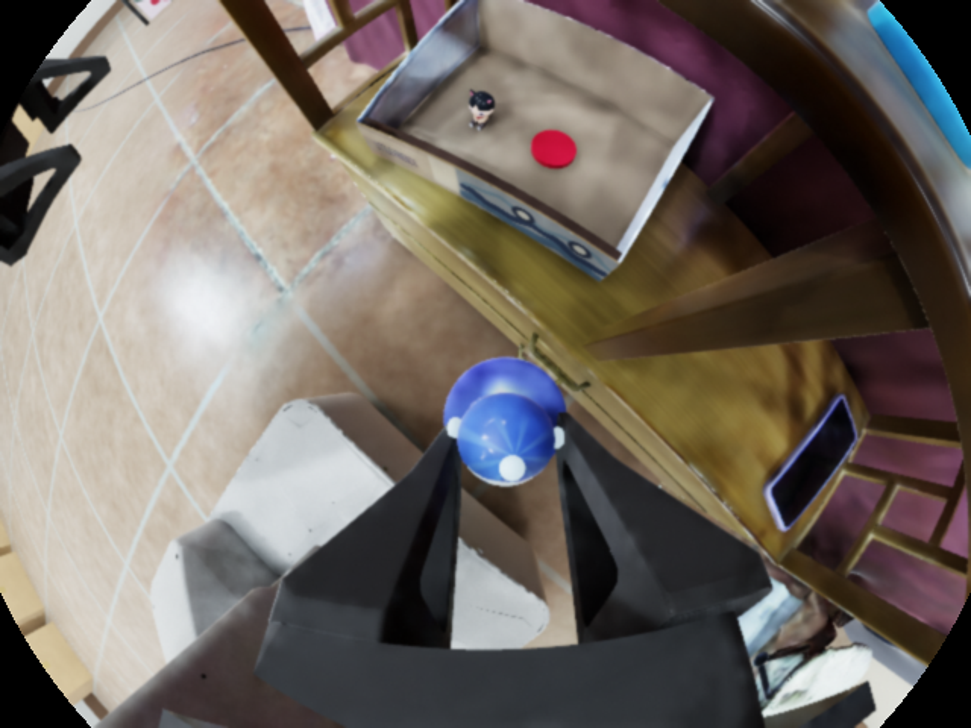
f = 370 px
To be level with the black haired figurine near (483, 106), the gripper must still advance 29.0 centimetres.
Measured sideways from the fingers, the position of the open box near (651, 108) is 16.2 centimetres to the right.
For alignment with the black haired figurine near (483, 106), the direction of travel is left.
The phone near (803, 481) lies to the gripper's right.
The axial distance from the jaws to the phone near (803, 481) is 9.2 centimetres.
